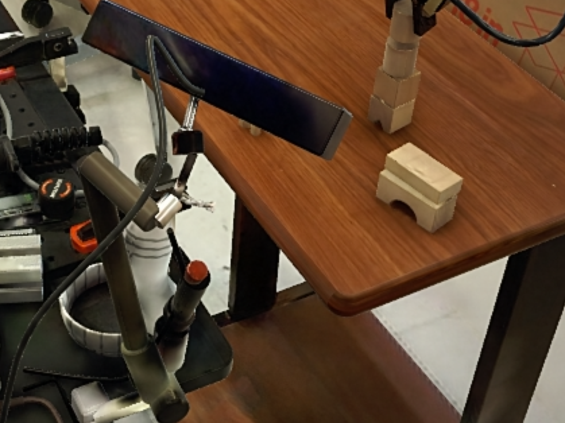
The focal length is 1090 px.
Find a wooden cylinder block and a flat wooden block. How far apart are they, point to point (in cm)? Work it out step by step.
Wooden cylinder block: pixel (405, 31), depth ≈ 95.5 cm
Flat wooden block: pixel (428, 177), depth ≈ 90.5 cm
Difference in the image plane ≈ 12.6 cm
Depth difference = 95.5 - 90.5 = 5.0 cm
Distance = √(difference in the image plane² + depth difference²) = √(12.6² + 5.0²) = 13.6 cm
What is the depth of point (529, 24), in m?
1.12
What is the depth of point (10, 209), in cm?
93.8
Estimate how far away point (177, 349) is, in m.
0.76
